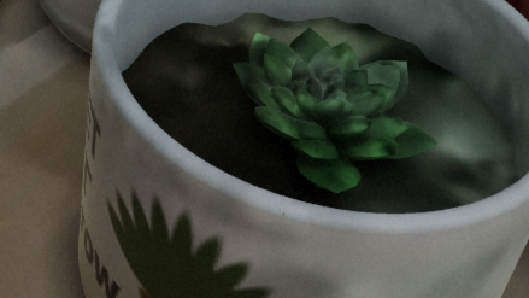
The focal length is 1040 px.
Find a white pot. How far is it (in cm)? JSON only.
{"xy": [311, 227], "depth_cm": 14.2}
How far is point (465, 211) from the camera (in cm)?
14.6
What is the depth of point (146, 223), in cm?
15.9
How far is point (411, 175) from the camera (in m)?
0.18
